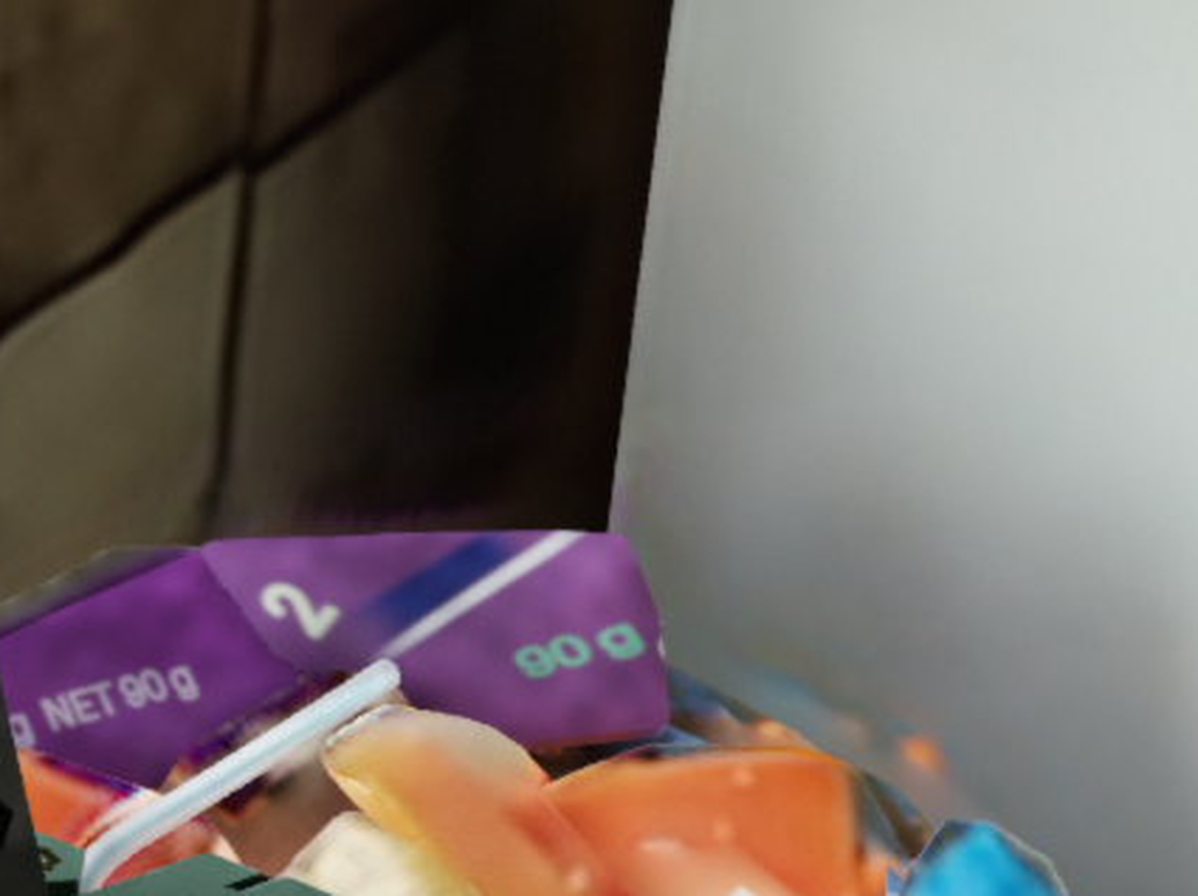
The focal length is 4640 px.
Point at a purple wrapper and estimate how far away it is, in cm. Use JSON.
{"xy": [460, 649], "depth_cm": 65.4}
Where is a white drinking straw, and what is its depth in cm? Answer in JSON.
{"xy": [128, 832], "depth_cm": 59.6}
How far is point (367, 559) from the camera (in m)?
0.658
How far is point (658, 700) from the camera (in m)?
0.663
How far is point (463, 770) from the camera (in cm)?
62.4
